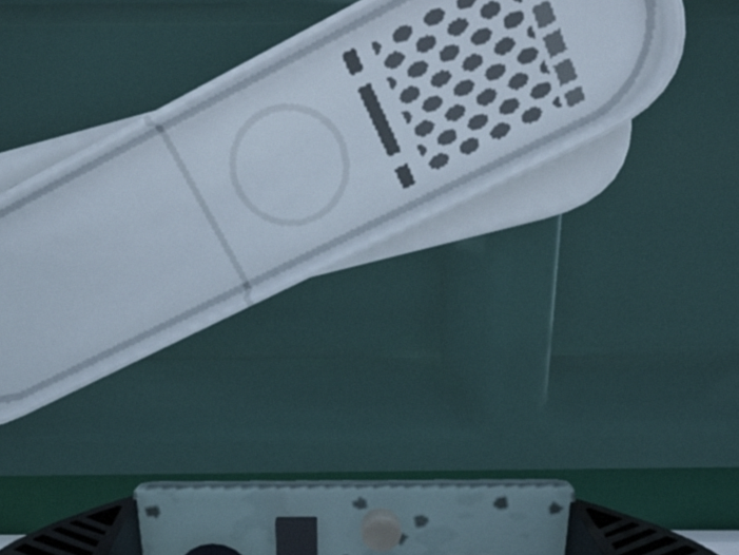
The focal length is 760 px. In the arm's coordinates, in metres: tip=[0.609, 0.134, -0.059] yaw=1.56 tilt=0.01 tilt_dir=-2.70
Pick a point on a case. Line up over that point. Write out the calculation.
Case: pixel (328, 156)
Spot straight below the gripper: (348, 439)
Offset right in the picture ≈ -0.005 m
Offset up in the picture ≈ 0.059 m
Picture right, in the arm's axes = (cos(yaw), sin(yaw)) = (cos(1.56), sin(1.56)) = (0.011, 1.000)
Picture up, in the arm's axes = (-sin(yaw), cos(yaw)) = (-1.000, 0.011)
Move = offset right × picture right + offset up × picture up = -0.005 × (0.011, 1.000) + 0.059 × (-1.000, 0.011) = (-0.059, -0.004) m
Goal = tip + move = (0.609, 0.134) + (-0.059, -0.004) = (0.550, 0.130) m
Distance to move = √((-0.059)² + (-0.004)²) = 0.059 m
Lined up already (within 0.02 m)? 0.059 ≥ 0.02, so no
